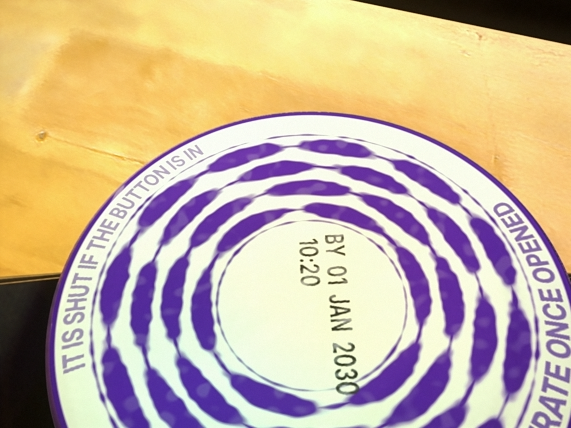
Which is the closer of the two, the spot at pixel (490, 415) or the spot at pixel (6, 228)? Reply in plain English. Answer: I'd say the spot at pixel (490, 415).
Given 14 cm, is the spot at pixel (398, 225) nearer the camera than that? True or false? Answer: true
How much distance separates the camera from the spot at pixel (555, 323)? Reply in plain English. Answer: The spot at pixel (555, 323) sits about 6.4 cm away.
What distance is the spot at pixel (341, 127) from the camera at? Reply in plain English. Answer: The depth is 8.4 cm.
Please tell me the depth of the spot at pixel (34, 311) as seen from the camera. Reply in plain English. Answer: Depth: 6.7 cm.
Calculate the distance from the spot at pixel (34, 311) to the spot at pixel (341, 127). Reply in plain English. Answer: It's about 5.1 cm.
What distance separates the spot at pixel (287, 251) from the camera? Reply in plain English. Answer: Looks like 7.4 cm.
